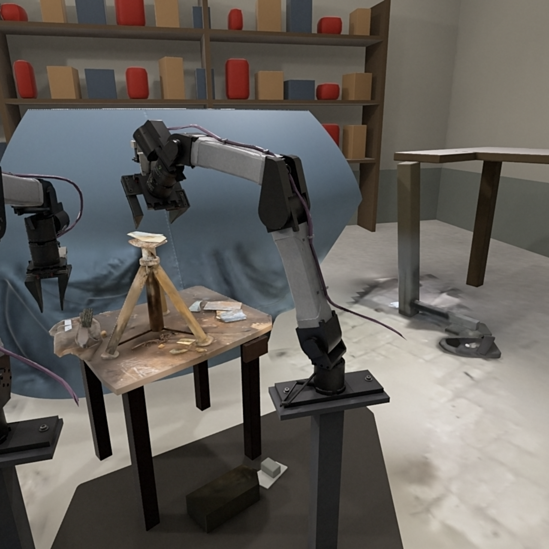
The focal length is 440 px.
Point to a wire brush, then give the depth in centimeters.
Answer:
[84, 320], 116.3 centimeters

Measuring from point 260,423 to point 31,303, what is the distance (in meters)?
0.902

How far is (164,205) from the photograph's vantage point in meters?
1.010

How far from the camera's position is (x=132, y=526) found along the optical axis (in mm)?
1139

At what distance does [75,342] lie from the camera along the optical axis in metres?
1.119

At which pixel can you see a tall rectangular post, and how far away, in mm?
[407,224], 2191 mm

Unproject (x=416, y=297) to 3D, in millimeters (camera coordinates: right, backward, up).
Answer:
(755, -2341, -122)

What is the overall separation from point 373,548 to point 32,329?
4.309 ft

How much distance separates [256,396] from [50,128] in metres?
1.269

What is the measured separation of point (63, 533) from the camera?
44.09 inches

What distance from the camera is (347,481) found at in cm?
127.6

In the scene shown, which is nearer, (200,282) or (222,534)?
(222,534)

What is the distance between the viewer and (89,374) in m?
1.269

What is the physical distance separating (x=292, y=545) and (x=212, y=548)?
0.197 metres

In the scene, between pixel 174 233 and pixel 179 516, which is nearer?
pixel 179 516

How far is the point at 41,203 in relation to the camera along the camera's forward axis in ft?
3.011

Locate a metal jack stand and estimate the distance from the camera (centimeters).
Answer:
[146,276], 109.5 centimeters

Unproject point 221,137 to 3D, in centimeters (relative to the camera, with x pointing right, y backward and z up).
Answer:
(-21.1, -176.3, 54.9)

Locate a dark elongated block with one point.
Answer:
[239,490]

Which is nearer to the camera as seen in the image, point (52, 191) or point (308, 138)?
point (52, 191)

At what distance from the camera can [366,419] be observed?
1.542 meters
